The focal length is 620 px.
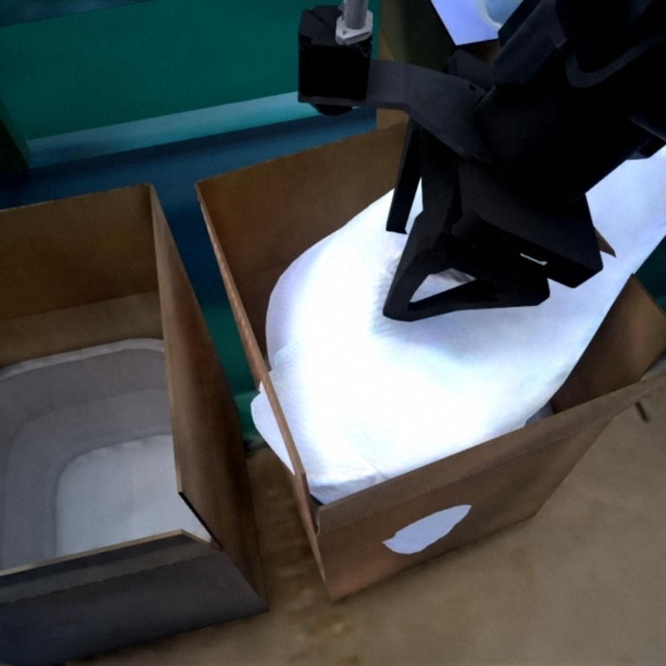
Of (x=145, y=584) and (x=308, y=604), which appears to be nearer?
(x=145, y=584)

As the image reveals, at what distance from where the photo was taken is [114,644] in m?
0.45

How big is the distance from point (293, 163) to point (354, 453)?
164 millimetres

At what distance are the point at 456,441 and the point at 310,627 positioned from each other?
10.18 inches

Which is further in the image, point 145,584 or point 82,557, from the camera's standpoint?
point 145,584

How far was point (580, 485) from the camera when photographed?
1.710 ft

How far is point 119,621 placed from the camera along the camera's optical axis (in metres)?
0.39

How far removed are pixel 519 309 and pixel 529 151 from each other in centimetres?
11.9

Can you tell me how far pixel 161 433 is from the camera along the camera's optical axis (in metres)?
0.52

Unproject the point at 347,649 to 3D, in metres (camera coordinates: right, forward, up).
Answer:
(0.011, 0.461, -0.234)

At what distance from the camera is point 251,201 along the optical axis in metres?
0.36

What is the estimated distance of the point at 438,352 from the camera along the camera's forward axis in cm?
31.4

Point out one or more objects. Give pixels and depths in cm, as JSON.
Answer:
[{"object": "brown cardboard box", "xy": [111, 599], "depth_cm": 34.6}]

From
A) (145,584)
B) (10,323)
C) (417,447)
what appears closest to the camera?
(417,447)

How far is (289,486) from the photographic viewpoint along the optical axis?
1.738 ft

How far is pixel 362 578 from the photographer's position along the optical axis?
451 mm

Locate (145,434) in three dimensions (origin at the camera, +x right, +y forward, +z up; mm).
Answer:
(-156, 519, -85)

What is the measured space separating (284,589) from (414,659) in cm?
10.9
